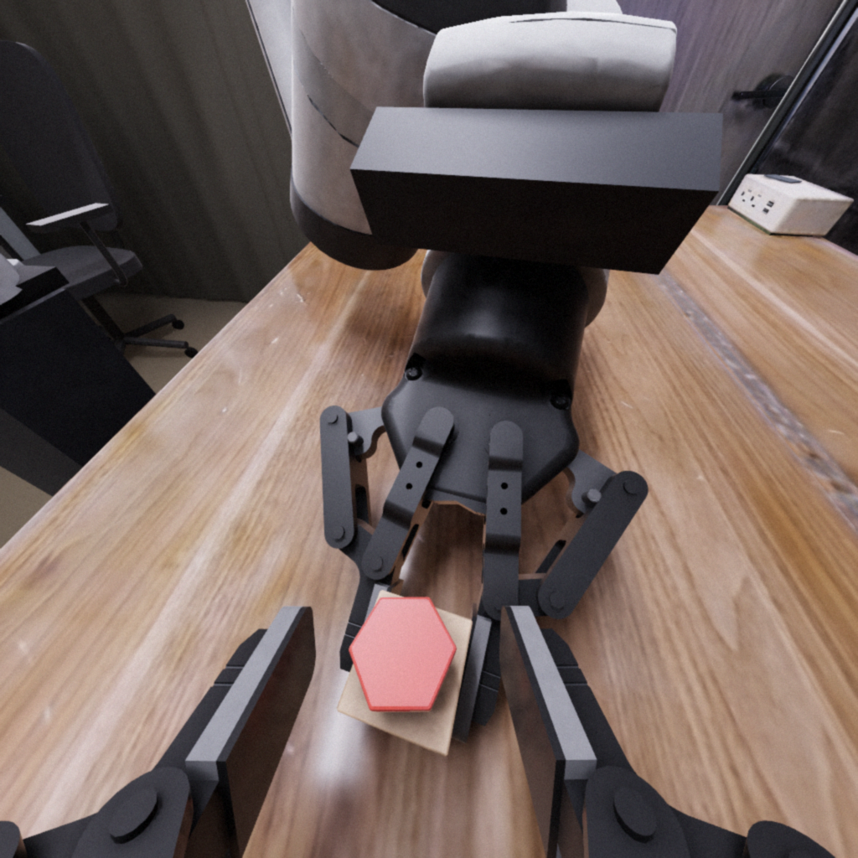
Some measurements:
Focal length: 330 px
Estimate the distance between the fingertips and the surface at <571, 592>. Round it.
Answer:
~2 in.
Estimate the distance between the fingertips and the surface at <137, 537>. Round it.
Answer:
~7 in.
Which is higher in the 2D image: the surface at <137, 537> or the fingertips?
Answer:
The surface at <137, 537>.
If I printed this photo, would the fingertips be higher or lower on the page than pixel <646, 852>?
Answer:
Higher.
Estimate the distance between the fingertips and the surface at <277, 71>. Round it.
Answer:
~13 in.
